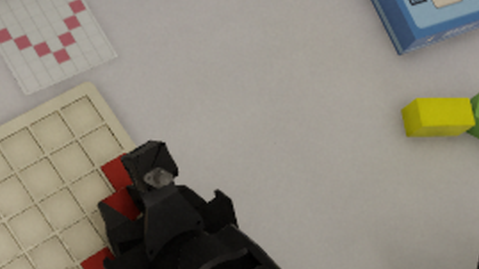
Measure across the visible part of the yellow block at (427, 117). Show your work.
Real size ≈ 6.6 cm
Endpoints: (402, 117), (473, 117)
Size in pixels = 473 - 402 = 71 px
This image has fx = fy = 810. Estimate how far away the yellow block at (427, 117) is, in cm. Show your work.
Distance = focal length × real size / size in pixels = 810 × 6.6 / 71 = 75.3 cm
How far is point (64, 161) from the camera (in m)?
0.662
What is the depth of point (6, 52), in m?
0.676
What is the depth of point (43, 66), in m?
0.682
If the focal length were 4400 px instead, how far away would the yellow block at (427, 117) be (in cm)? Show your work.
Distance = focal length × real size / size in pixels = 4400 × 6.6 / 71 = 409.0 cm
